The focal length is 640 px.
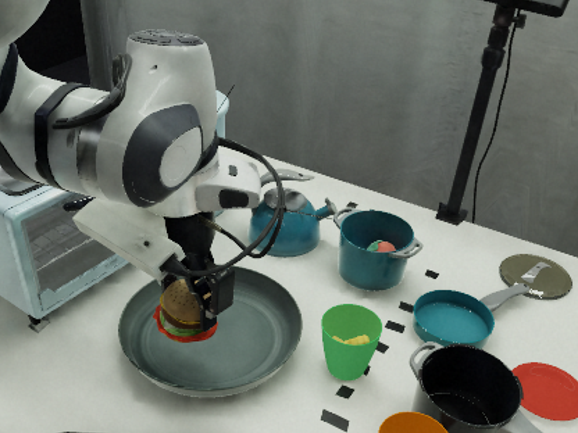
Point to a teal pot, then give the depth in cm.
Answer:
(353, 260), 97.1 cm

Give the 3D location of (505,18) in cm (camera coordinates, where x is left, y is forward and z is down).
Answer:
(-32.7, 100.4, -29.9)

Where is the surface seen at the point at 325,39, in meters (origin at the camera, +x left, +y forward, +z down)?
(-0.092, 1.652, -0.445)

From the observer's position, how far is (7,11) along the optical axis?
357 millimetres

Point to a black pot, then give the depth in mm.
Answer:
[449, 390], 816 mm

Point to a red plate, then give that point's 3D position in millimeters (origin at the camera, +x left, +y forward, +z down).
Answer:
[556,394], at (-347, 833, 232)

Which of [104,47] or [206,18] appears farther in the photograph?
[104,47]

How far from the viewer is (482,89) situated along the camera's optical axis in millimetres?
1064

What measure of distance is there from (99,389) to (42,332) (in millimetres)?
144

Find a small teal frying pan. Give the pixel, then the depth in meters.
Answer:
[455,315], 0.953 meters

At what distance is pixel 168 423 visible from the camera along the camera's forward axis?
76.5 centimetres

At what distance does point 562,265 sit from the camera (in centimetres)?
107.3

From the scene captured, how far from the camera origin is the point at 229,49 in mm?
1763

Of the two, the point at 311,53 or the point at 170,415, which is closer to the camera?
the point at 170,415

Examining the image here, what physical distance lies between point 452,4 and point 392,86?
0.786 feet

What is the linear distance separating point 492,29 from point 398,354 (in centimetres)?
52.4

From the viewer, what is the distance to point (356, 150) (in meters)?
1.749

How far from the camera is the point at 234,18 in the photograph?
1.716 metres

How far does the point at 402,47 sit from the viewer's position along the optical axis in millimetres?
1558

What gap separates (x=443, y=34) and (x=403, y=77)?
0.466 feet

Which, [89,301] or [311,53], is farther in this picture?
[311,53]
